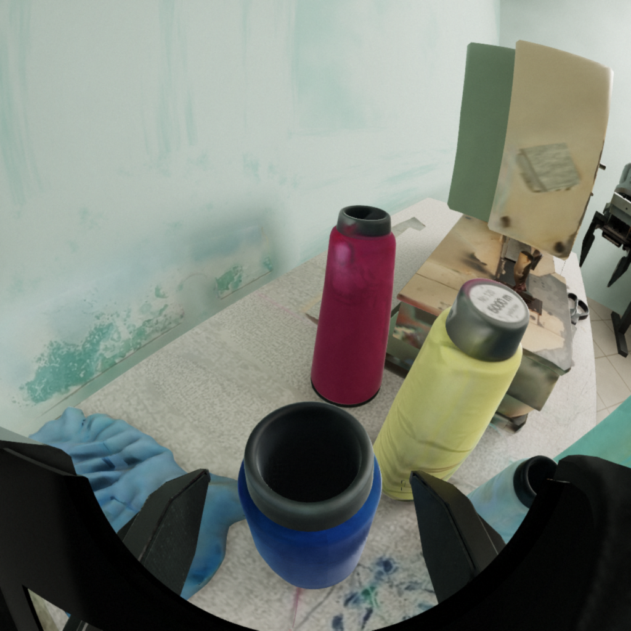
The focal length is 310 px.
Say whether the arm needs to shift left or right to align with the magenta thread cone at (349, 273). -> Right.
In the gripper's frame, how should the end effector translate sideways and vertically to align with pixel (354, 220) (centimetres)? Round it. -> You'd move 3 centimetres right and 9 centimetres up.
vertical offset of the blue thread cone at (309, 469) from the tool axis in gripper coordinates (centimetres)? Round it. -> Down 1 centimetre.
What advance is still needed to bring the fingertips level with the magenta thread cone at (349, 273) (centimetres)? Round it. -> About 12 centimetres.
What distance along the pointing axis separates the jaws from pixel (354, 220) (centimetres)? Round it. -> About 11 centimetres.
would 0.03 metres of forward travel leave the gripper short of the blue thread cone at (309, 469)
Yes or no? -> No.
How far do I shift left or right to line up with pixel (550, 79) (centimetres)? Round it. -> Right 17 centimetres.
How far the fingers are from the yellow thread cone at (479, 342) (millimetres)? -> About 85 millimetres.
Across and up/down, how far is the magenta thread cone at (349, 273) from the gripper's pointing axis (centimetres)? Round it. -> Move 2 centimetres right and 6 centimetres up.
